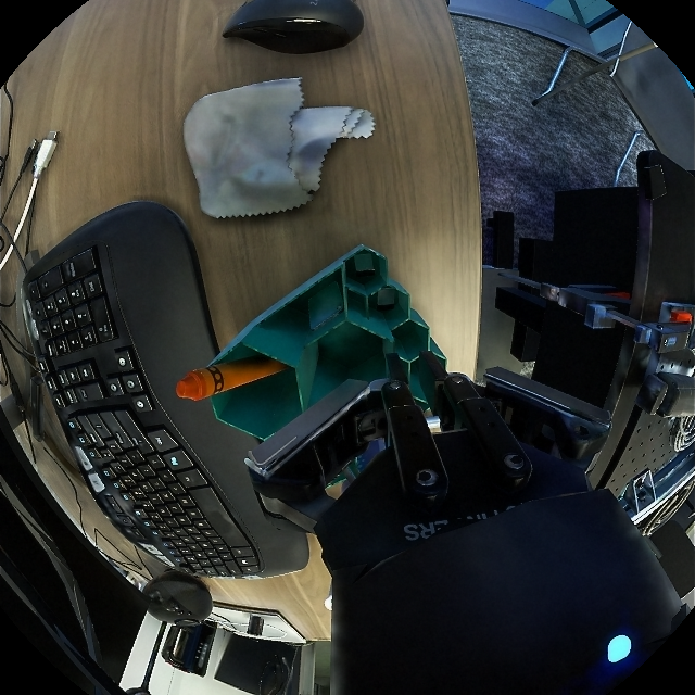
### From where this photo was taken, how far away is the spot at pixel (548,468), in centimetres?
7.0 centimetres, roughly.

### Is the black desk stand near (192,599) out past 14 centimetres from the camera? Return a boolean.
True

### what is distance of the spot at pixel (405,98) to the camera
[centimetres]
Approximately 16.0 centimetres.

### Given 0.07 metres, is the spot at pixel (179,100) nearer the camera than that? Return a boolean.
False

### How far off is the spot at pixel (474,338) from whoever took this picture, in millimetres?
229 millimetres from the camera.

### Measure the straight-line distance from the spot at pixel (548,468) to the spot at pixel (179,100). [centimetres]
Best guess: 31.4 centimetres.

